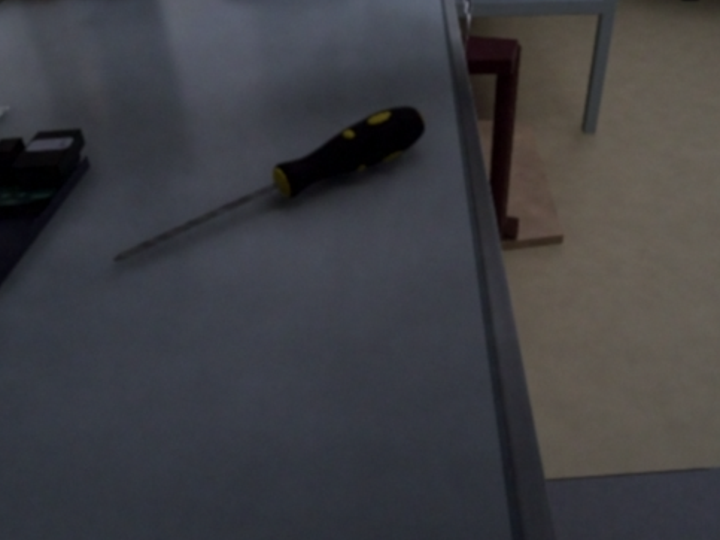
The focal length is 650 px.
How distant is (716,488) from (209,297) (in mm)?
607

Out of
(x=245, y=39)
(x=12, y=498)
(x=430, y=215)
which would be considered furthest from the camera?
(x=245, y=39)

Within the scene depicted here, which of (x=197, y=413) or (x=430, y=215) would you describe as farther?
(x=430, y=215)

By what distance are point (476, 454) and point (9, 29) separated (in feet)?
1.677

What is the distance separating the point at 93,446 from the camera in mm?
200

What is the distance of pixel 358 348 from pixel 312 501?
57 mm

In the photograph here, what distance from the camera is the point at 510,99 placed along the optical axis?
1163mm

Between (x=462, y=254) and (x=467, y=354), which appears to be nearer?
(x=467, y=354)

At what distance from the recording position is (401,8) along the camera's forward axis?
51.5 cm

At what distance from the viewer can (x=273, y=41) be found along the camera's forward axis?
468 mm

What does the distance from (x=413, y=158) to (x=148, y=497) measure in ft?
0.651

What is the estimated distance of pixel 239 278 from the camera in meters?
0.257

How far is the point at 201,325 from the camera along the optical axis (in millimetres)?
237

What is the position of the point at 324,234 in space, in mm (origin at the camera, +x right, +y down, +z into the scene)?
(-15, -15, 276)

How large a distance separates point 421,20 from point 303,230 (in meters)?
0.283

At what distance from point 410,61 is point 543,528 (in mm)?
326

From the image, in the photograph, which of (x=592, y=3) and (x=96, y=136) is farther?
(x=592, y=3)

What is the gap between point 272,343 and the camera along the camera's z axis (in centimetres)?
22.8

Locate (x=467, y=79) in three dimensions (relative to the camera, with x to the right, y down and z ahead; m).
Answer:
(0.067, -0.119, 0.396)

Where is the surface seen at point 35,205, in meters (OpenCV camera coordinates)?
(-0.148, -0.030, 0.304)

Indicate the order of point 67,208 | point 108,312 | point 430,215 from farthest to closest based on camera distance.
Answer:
point 67,208 > point 430,215 > point 108,312

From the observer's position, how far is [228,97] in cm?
39.2

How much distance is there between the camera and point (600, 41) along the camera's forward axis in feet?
5.448
